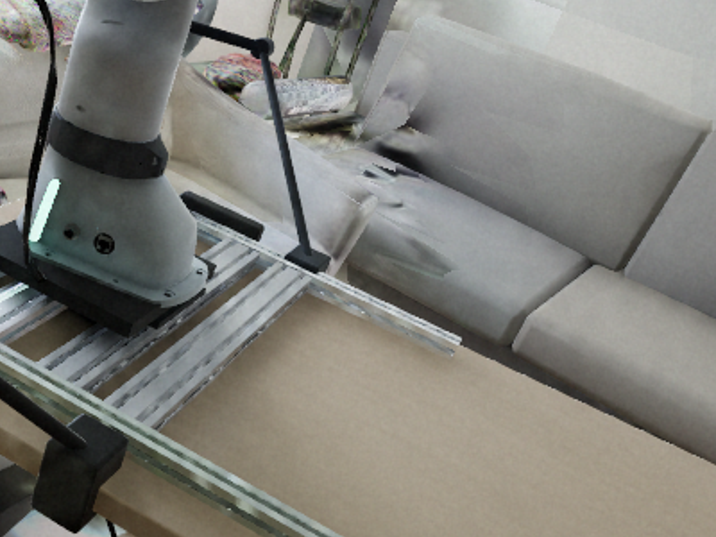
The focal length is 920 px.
Along the camera's viewing axis, point column 74, row 344 is 85.6 centimeters out.
Along the camera's viewing axis, point column 530, row 460 is 103.8 centimeters out.
Along the camera's viewing axis, point column 99, row 119 is 89.5 centimeters out.
Along the camera's viewing axis, point column 18, row 485 is 145.6 centimeters out.
